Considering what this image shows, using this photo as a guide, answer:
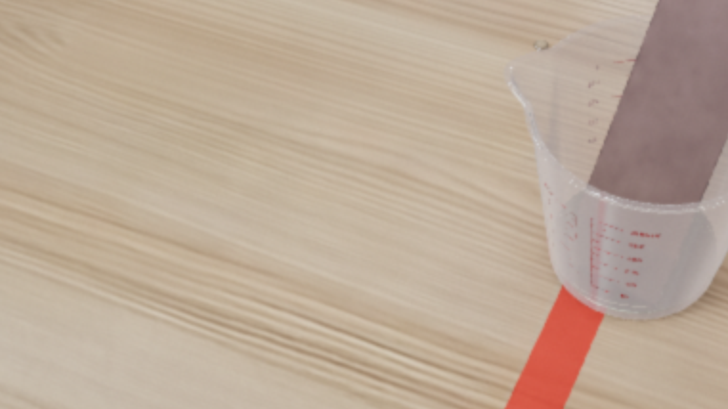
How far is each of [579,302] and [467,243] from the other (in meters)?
0.054

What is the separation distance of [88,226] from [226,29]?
5.07 inches

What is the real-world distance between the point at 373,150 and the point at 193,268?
9.6 cm

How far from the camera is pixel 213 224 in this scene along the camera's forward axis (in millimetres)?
536

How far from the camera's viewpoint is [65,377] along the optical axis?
49.3 centimetres

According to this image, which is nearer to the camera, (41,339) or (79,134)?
(41,339)

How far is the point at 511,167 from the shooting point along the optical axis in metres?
0.544

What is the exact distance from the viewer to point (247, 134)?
1.860 feet

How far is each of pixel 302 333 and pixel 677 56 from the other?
18.0 cm

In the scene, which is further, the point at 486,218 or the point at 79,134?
the point at 79,134

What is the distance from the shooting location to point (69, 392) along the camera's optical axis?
489 millimetres

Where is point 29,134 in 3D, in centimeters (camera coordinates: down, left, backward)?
(-3.2, 15.2, -57.6)

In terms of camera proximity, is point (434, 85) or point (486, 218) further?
point (434, 85)

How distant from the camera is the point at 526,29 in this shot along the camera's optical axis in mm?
597

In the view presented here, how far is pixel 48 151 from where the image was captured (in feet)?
1.866

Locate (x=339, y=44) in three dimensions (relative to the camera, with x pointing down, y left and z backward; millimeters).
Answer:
(-76, 12, -599)

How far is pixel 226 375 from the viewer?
19.22 inches

